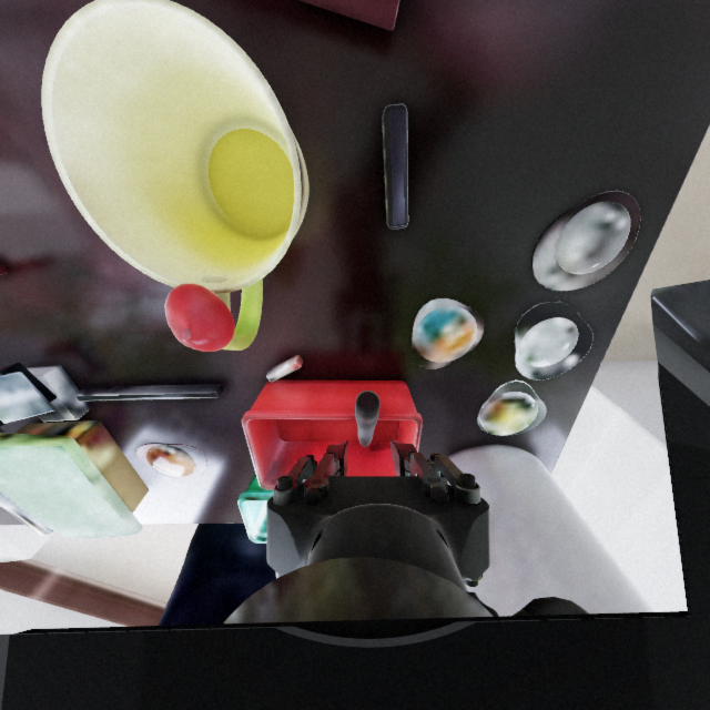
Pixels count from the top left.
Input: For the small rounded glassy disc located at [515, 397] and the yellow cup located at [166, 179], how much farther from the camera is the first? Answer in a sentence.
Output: In this image, the small rounded glassy disc located at [515, 397] is behind the yellow cup located at [166, 179] by roughly 0.113 meters.
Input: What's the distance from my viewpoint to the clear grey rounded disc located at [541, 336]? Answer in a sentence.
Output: The distance from the camera to the clear grey rounded disc located at [541, 336] comes out to 0.240 meters.
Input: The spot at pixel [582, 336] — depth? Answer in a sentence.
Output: The distance from the camera to the spot at pixel [582, 336] comes out to 0.242 meters.
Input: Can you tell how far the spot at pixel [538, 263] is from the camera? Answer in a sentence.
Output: The range from the camera to the spot at pixel [538, 263] is 0.212 meters.
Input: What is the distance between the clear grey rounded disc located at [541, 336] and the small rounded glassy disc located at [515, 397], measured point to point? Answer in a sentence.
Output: The estimated distance from the small rounded glassy disc located at [515, 397] to the clear grey rounded disc located at [541, 336] is 0.066 meters.
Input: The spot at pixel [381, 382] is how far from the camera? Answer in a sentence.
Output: The depth of the spot at pixel [381, 382] is 0.264 meters.
